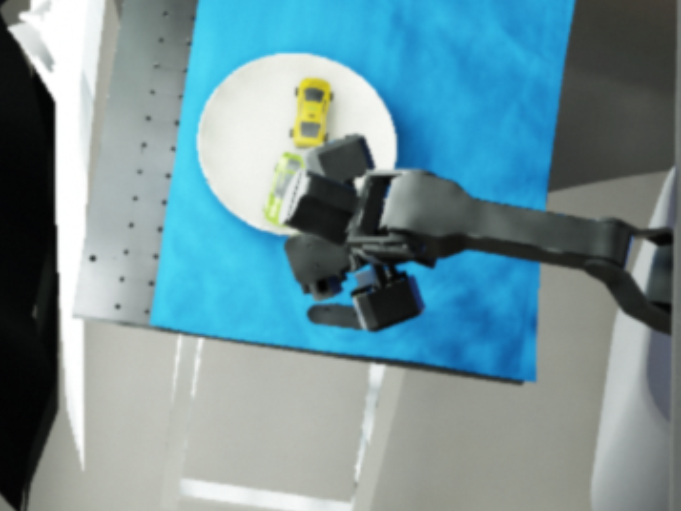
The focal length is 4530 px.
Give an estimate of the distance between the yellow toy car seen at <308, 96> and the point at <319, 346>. Around 0.26m, point to point.
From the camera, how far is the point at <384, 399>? Close to 4.75m.
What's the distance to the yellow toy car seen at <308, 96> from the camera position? 4.53m.
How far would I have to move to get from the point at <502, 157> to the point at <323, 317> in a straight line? 0.25m
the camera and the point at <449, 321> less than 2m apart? No
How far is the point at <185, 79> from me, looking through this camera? 4.56m from the camera.
